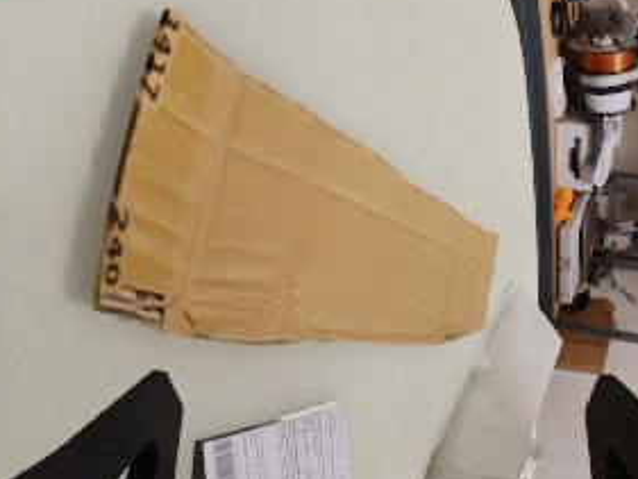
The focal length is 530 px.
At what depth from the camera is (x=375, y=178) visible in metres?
0.306

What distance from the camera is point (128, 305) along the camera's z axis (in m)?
0.172

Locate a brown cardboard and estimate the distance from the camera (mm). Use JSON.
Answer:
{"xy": [198, 216], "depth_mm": 197}

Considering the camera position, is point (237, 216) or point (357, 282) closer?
point (237, 216)

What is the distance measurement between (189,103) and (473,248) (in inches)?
13.12

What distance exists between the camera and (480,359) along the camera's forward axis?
0.518 metres

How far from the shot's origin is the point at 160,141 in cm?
17.5

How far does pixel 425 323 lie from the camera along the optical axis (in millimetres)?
392

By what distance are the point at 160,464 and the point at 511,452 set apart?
0.412 meters

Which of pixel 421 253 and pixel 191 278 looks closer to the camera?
pixel 191 278

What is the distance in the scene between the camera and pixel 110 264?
164 millimetres

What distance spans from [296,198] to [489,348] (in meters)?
0.361

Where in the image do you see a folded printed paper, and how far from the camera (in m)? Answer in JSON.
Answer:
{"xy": [300, 473], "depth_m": 0.270}

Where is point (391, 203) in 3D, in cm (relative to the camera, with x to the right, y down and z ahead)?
(4.5, -2.3, 32.6)

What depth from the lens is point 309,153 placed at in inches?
9.88

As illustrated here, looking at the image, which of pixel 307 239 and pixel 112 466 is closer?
pixel 112 466

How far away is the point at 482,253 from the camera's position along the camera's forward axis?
18.69 inches

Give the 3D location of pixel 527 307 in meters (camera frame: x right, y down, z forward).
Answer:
(0.233, 0.080, 0.558)

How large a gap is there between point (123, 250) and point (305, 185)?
0.106m
